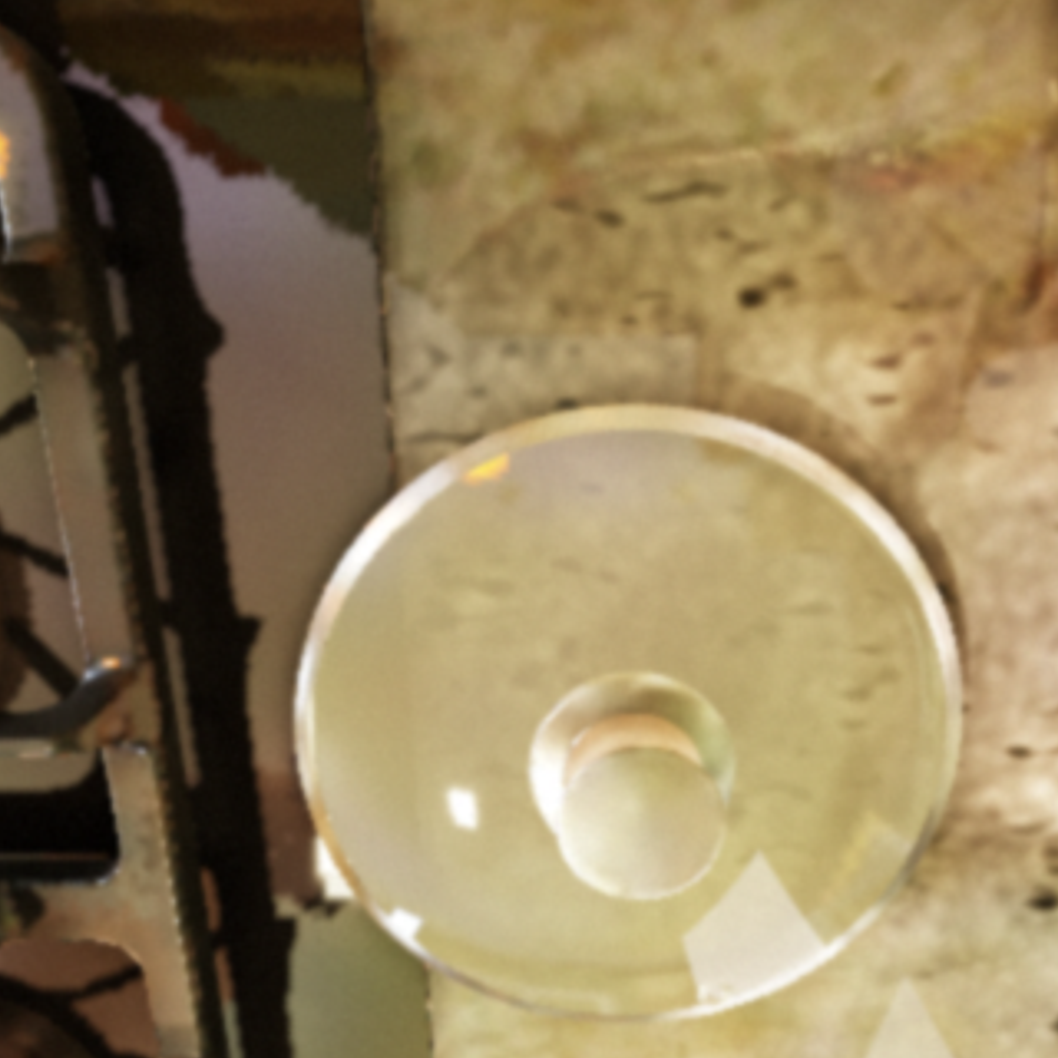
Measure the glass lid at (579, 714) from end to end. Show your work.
Physical span ≈ 18.8 cm
Edges: (295, 714), (962, 714)
Span in pixels = 962 − 295 = 667 px
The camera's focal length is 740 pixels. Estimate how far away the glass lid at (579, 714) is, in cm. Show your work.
Distance from the camera = focal length × physical span ÷ span in pixels = 740 × 18.8 ÷ 667 = 20.9 cm
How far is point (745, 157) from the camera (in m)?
0.189
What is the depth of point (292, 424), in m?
0.204
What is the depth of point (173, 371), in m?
0.201
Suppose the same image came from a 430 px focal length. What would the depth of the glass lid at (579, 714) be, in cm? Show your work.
Distance from the camera = focal length × physical span ÷ span in pixels = 430 × 18.8 ÷ 667 = 12.1 cm
